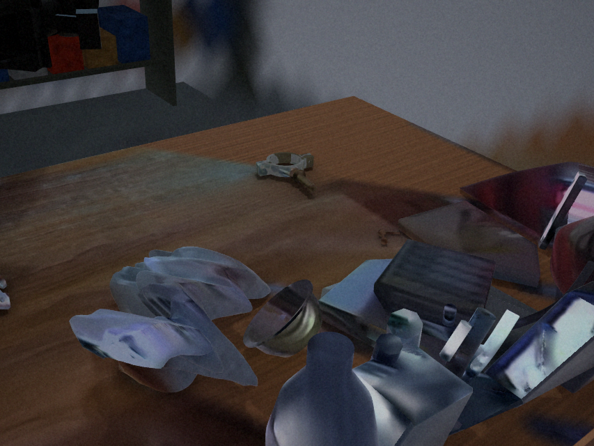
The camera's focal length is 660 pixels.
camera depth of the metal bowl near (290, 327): 63.2 centimetres.
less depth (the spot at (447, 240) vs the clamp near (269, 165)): The spot at (447, 240).
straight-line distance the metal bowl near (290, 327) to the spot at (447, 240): 31.2 centimetres.
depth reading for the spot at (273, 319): 70.4 centimetres.
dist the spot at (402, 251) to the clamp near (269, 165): 31.9 centimetres.
